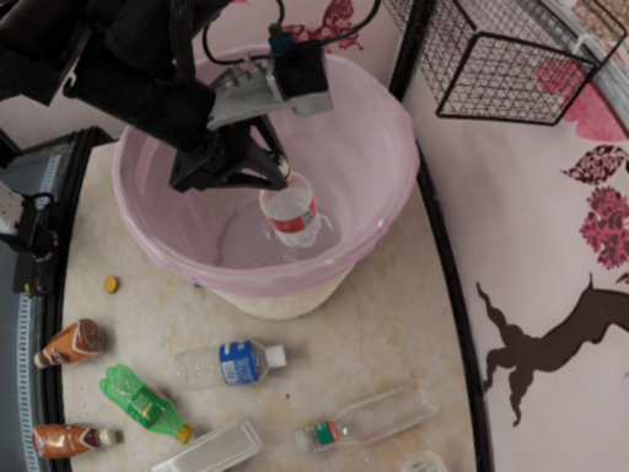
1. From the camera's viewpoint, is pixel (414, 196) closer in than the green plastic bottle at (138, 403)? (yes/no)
No.
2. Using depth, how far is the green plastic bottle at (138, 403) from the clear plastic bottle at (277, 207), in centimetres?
33.9 centimeters.
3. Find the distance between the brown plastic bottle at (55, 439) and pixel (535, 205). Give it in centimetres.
79.2 centimeters.
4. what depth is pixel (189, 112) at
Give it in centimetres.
20.5 centimeters.
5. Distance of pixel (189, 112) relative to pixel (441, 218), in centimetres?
50.6 centimeters.
